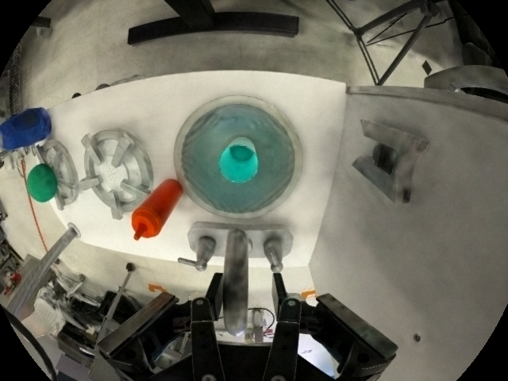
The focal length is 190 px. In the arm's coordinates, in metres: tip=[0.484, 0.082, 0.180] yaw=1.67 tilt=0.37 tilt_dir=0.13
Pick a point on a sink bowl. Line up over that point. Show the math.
Sink bowl: at (208, 181)
Spot straight below the gripper: (249, 191)
Error right in the picture ≈ -0.062 m
Error up in the picture ≈ 0.018 m
Picture right, in the arm's axes = (cos(yaw), sin(yaw)) = (cos(1.67), sin(1.67)) = (-0.099, 0.995)
Picture up, in the arm's axes = (-sin(yaw), cos(yaw)) = (-0.995, -0.099)
Move = error right × picture right + error up × picture up = -0.062 × (-0.099, 0.995) + 0.018 × (-0.995, -0.099) = (-0.012, -0.063) m
New position = tip + move = (0.484, 0.082) + (-0.012, -0.063) = (0.472, 0.019) m
Length of the move = √((-0.012)² + (-0.063)²) = 0.064 m
Lined up before the move (within 0.02 m)? 0.064 ≥ 0.02, so no
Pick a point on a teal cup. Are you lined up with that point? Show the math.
Teal cup: at (236, 158)
Spot straight below the gripper: (249, 191)
Error right in the picture ≈ -0.021 m
Error up in the picture ≈ 0.045 m
Picture right, in the arm's axes = (cos(yaw), sin(yaw)) = (cos(1.67), sin(1.67)) = (-0.099, 0.995)
Picture up, in the arm's axes = (-sin(yaw), cos(yaw)) = (-0.995, -0.099)
Move = error right × picture right + error up × picture up = -0.021 × (-0.099, 0.995) + 0.045 × (-0.995, -0.099) = (-0.043, -0.025) m
New position = tip + move = (0.484, 0.082) + (-0.043, -0.025) = (0.441, 0.057) m
Length of the move = √((-0.043)² + (-0.025)²) = 0.050 m
Lined up (within 0.02 m)? 0.050 ≥ 0.02, so no
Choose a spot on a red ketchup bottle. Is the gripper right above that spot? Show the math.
Red ketchup bottle: at (150, 213)
Spot straight below the gripper: (249, 191)
Error right in the picture ≈ -0.095 m
Error up in the picture ≈ 0.039 m (measured in the arm's xy plane; from this camera angle, the point appears below the landing spot)
Picture right, in the arm's axes = (cos(yaw), sin(yaw)) = (cos(1.67), sin(1.67)) = (-0.099, 0.995)
Picture up, in the arm's axes = (-sin(yaw), cos(yaw)) = (-0.995, -0.099)
Move = error right × picture right + error up × picture up = -0.095 × (-0.099, 0.995) + 0.039 × (-0.995, -0.099) = (-0.029, -0.098) m
New position = tip + move = (0.484, 0.082) + (-0.029, -0.098) = (0.455, -0.016) m
Length of the move = √((-0.029)² + (-0.098)²) = 0.102 m
Lined up (within 0.02 m)? 0.102 ≥ 0.02, so no
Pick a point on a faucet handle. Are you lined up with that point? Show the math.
Faucet handle: at (276, 250)
Spot straight below the gripper: (249, 191)
Error right in the picture ≈ 0.037 m
Error up in the picture ≈ -0.052 m
Picture right, in the arm's axes = (cos(yaw), sin(yaw)) = (cos(1.67), sin(1.67)) = (-0.099, 0.995)
Picture up, in the arm's axes = (-sin(yaw), cos(yaw)) = (-0.995, -0.099)
Move = error right × picture right + error up × picture up = 0.037 × (-0.099, 0.995) + (-0.052) × (-0.995, -0.099) = (0.048, 0.042) m
New position = tip + move = (0.484, 0.082) + (0.048, 0.042) = (0.532, 0.124) m
Length of the move = √(0.048² + 0.042²) = 0.064 m
Lined up (within 0.02 m)? 0.064 ≥ 0.02, so no
